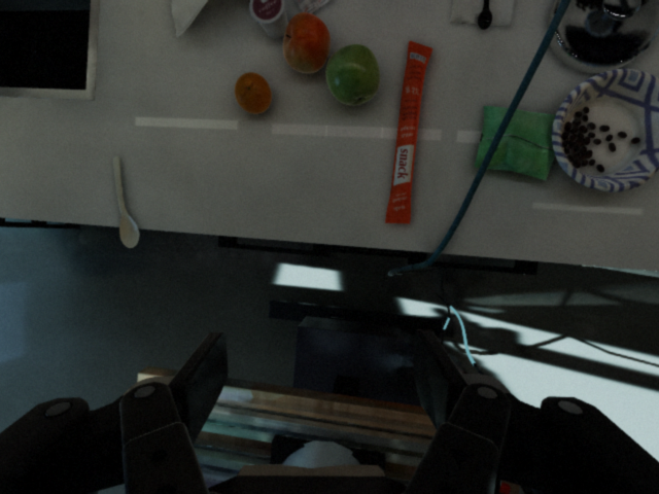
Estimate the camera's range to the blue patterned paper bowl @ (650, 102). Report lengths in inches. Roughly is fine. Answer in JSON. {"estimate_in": 16}
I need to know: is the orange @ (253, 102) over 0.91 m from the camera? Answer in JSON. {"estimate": false}
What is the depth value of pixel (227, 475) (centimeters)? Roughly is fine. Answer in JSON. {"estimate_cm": 51}
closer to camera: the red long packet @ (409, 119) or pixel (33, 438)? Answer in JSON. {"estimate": "pixel (33, 438)"}
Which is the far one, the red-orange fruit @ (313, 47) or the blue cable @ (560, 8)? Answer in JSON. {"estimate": "red-orange fruit"}
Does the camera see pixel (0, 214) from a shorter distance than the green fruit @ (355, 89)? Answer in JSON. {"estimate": false}
